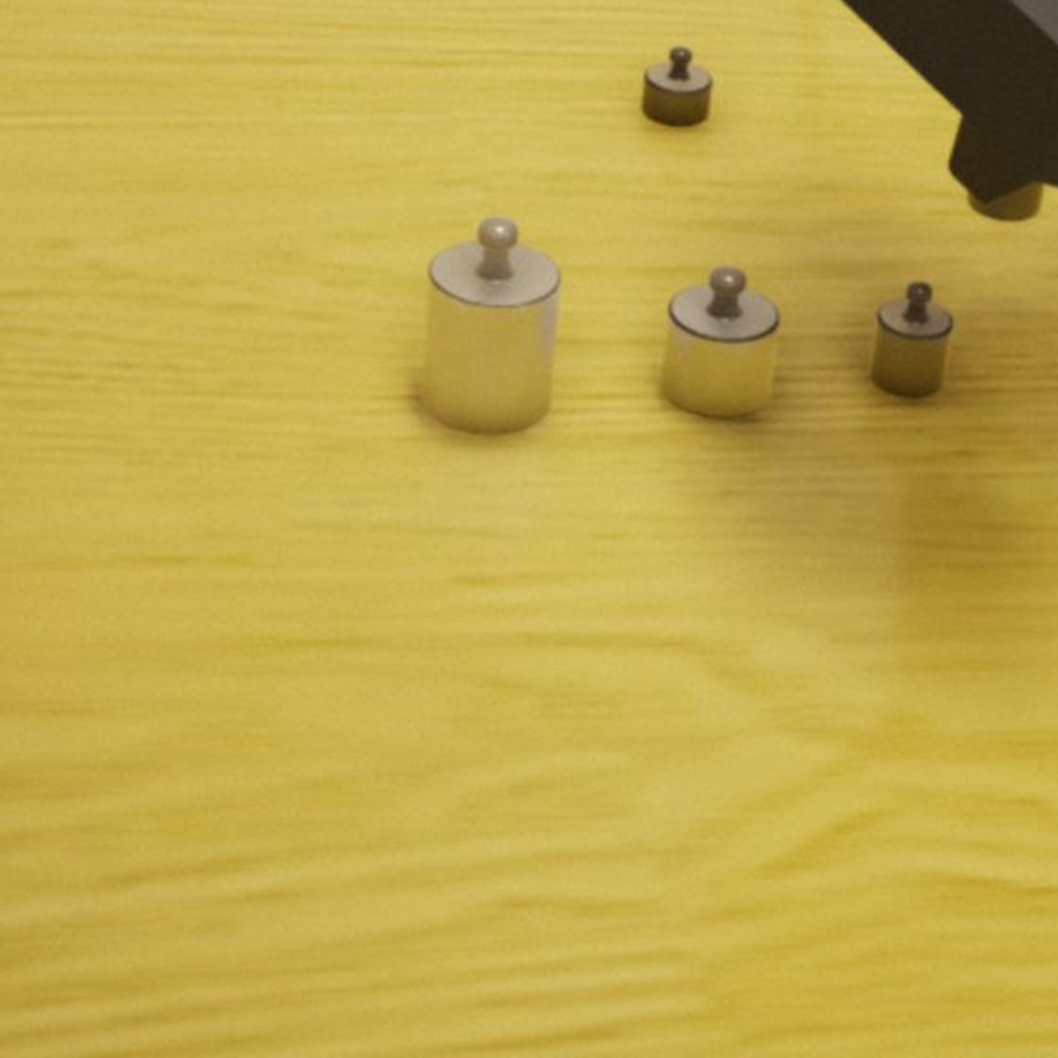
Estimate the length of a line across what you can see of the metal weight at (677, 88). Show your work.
True size ~ 1.7 cm
Edge pixels: (677, 47), (677, 125)
Size in the image = 125 - 47 = 78 px
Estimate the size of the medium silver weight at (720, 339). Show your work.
True size ~ 2.8 cm
Edge pixels: (713, 418), (728, 266)
Size in the image = sqrt((728 - 713)**2 + (418 - 266)**2) = 153 px
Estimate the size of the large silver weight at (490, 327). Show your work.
True size ~ 3.9 cm
Edge pixels: (485, 433), (497, 217)
Size in the image = sqrt((497 - 485)**2 + (433 - 217)**2) = 216 px
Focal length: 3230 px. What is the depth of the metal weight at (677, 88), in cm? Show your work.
Distance from the camera = focal length * true size / size in the image = 3230 * 1.7 / 78 = 70.4 cm
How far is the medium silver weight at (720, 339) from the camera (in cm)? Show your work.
Distance from the camera = focal length * true size / size in the image = 3230 * 2.8 / 153 = 59.1 cm
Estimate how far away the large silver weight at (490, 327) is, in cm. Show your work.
Distance from the camera = focal length * true size / size in the image = 3230 * 3.9 / 216 = 58.3 cm
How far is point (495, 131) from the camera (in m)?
0.671
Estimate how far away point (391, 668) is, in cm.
51.2
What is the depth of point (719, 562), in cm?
54.9
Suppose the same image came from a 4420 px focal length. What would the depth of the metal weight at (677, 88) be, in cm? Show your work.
Distance from the camera = focal length * true size / size in the image = 4420 * 1.7 / 78 = 96.3 cm
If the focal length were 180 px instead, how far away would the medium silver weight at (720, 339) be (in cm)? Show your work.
Distance from the camera = focal length * true size / size in the image = 180 * 2.8 / 153 = 3.3 cm
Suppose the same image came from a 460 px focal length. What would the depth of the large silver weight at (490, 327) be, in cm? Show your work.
Distance from the camera = focal length * true size / size in the image = 460 * 3.9 / 216 = 8.3 cm
